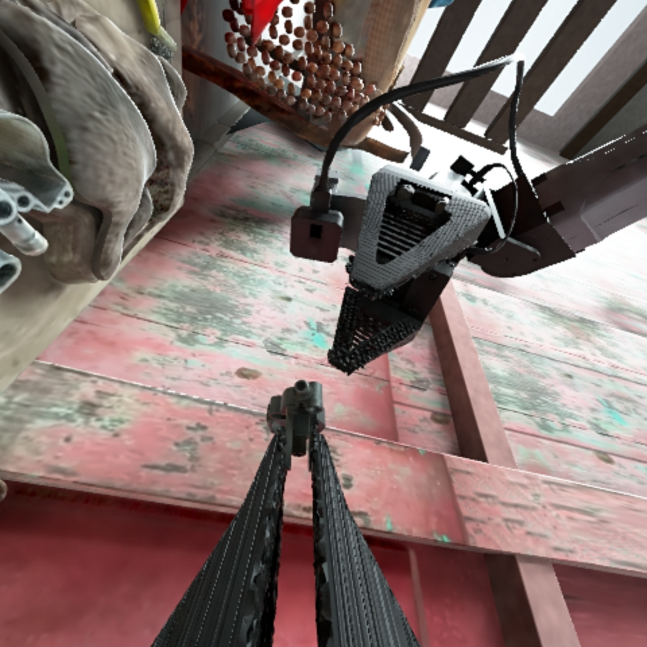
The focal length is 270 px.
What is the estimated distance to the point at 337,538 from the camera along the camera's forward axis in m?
0.077

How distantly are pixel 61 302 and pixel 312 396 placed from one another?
0.774 ft

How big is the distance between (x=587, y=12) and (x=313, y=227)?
1.105 metres

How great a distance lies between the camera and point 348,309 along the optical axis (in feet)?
0.720

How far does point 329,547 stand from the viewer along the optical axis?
0.076 meters

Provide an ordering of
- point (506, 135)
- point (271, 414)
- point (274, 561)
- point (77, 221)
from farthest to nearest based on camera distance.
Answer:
1. point (506, 135)
2. point (77, 221)
3. point (271, 414)
4. point (274, 561)

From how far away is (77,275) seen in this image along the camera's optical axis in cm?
18.9

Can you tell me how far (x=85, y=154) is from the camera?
0.418ft

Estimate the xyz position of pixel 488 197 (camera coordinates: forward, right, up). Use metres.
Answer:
(0.252, 0.156, 0.128)

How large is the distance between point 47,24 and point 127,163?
6.3 cm

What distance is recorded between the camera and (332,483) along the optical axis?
0.305 ft

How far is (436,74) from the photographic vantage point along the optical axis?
751 millimetres

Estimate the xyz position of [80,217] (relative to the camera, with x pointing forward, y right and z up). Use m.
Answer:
(0.163, -0.161, 0.074)

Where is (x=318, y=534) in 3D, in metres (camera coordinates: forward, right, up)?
(0.078, -0.002, -0.050)

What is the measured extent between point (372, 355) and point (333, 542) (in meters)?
0.129

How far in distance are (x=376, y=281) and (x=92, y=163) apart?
0.166 metres

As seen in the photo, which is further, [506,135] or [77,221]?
[506,135]

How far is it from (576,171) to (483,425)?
318 mm

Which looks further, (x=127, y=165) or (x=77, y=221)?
(x=77, y=221)

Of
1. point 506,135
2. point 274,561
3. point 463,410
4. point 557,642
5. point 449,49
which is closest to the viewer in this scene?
point 274,561

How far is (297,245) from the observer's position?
0.223 metres

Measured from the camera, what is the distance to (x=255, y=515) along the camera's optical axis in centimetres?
8.2

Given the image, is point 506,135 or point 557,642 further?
point 506,135
